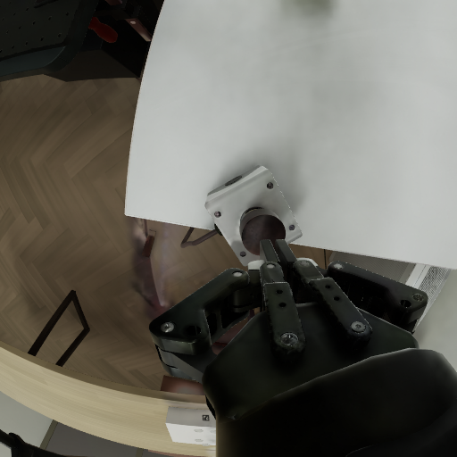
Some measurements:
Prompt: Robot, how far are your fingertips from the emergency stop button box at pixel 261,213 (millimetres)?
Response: 36 millimetres

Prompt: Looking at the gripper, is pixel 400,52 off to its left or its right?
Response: right

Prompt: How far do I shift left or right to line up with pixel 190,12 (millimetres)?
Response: 77 millimetres left

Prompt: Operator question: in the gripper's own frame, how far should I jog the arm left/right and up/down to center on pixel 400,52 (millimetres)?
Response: 219 millimetres right / 243 millimetres up

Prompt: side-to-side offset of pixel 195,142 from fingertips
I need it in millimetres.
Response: 68 millimetres left

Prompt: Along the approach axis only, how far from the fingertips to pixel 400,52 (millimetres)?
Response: 125 millimetres

